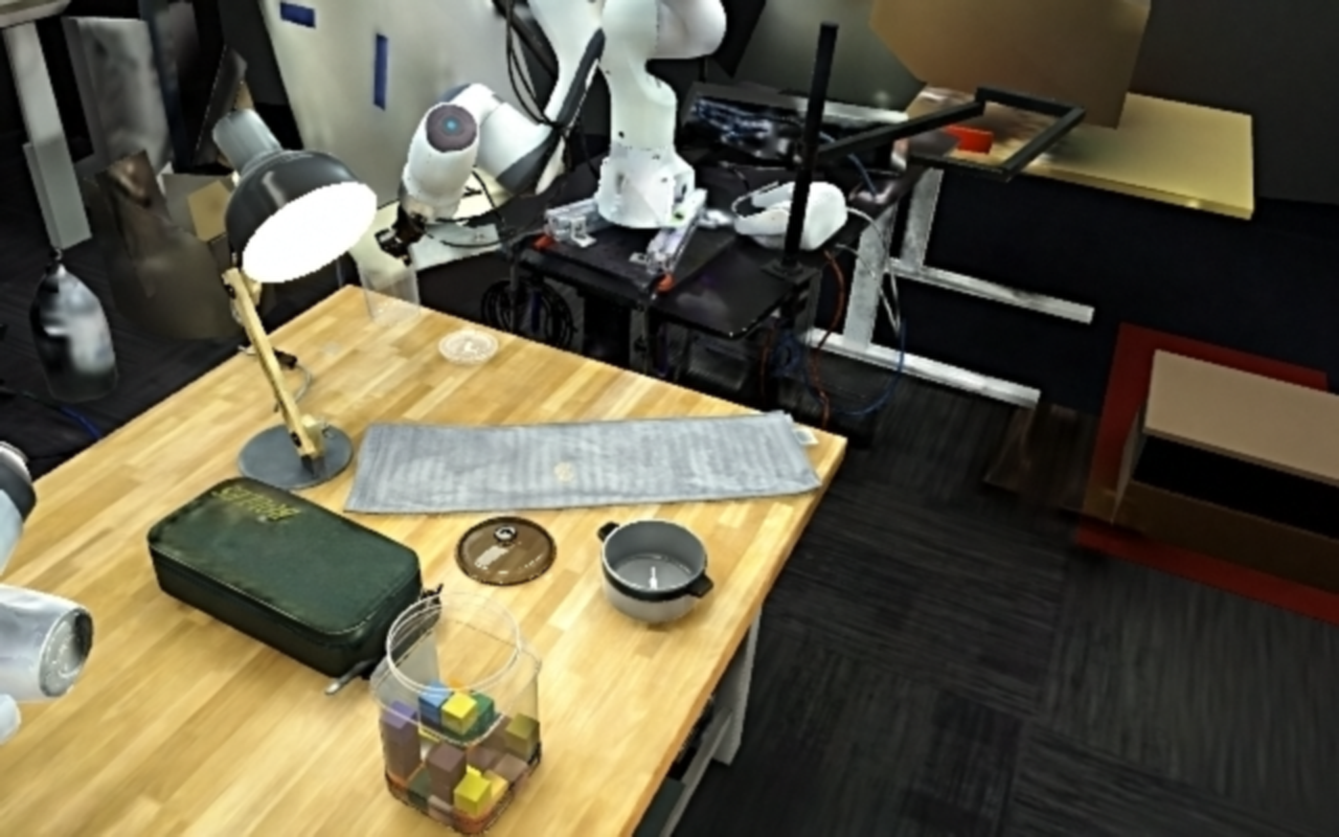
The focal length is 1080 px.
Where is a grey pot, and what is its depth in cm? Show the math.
Pixel: (672, 576)
Edge pixels: (602, 575), (706, 563)
Span in pixels = √((706 - 602)² + (575 - 563)²) = 105 px
Physical span ≈ 12.9 cm
Distance from the camera = focal length × physical span / span in pixels = 1080 × 12.9 / 105 = 132.7 cm
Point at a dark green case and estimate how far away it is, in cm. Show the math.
Pixel: (314, 578)
Edge pixels: (247, 635), (328, 508)
Span in pixels = √((328 - 247)² + (635 - 508)²) = 151 px
Physical span ≈ 16.9 cm
Distance from the camera = focal length × physical span / span in pixels = 1080 × 16.9 / 151 = 120.9 cm
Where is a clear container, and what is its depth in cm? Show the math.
Pixel: (461, 639)
Edge pixels: (456, 592), (456, 830)
Span in pixels = 830 - 592 = 238 px
Physical span ≈ 22.2 cm
Distance from the camera = focal length × physical span / span in pixels = 1080 × 22.2 / 238 = 100.7 cm
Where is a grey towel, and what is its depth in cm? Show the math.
Pixel: (770, 467)
Edge pixels: (355, 470), (807, 456)
Span in pixels = √((807 - 355)² + (470 - 456)²) = 452 px
Physical span ≈ 62.5 cm
Distance from the camera = focal length × physical span / span in pixels = 1080 × 62.5 / 452 = 149.3 cm
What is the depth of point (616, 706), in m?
1.168
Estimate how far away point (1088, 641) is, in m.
2.331
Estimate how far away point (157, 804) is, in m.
1.035
